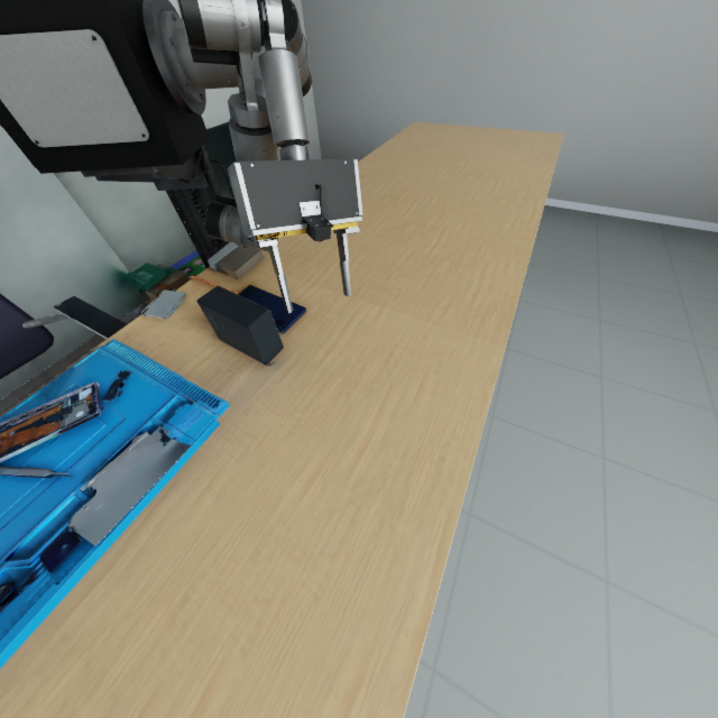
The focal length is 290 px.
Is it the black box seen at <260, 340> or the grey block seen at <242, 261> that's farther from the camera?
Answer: The grey block.
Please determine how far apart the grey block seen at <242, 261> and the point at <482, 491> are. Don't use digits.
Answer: One hundred five centimetres.
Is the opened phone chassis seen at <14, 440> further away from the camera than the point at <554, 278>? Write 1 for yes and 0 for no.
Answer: 0
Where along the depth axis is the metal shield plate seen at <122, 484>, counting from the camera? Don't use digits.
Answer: Thirty-seven centimetres.
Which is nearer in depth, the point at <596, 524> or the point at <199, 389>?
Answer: The point at <199, 389>.
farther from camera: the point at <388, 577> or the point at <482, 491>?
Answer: The point at <482, 491>.
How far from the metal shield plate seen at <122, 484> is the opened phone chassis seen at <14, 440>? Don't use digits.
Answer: Twenty centimetres.
